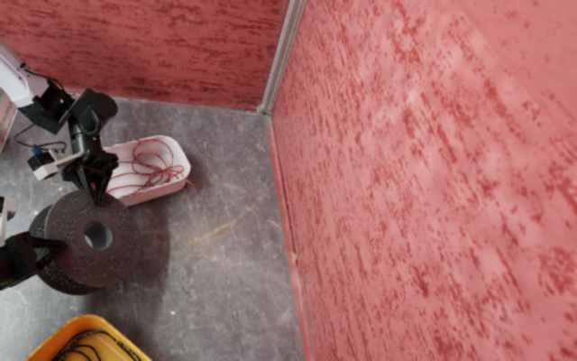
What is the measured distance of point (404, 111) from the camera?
0.551 meters

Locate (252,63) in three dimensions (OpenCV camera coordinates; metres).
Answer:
(-0.112, -0.367, 1.213)

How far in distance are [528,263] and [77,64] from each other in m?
1.210

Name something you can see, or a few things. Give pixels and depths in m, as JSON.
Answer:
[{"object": "grey round spool", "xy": [74, 265], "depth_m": 0.695}, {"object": "black cable", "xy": [59, 355], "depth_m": 0.726}]

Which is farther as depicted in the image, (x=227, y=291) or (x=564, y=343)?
(x=227, y=291)

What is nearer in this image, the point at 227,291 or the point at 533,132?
the point at 533,132

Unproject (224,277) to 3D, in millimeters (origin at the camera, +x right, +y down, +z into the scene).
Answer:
(-153, 231, 918)

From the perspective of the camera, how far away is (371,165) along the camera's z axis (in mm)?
638

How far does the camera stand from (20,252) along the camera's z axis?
58.4 centimetres

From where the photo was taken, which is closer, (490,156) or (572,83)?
(572,83)

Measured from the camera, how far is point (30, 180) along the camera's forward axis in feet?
3.081

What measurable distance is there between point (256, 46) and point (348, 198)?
0.659m

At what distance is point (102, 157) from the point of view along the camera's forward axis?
0.780 meters

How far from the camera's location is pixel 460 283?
1.443 ft

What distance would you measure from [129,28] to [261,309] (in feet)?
2.703

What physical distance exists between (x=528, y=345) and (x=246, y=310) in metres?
0.632

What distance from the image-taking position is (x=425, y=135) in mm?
504

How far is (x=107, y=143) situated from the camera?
1.066m
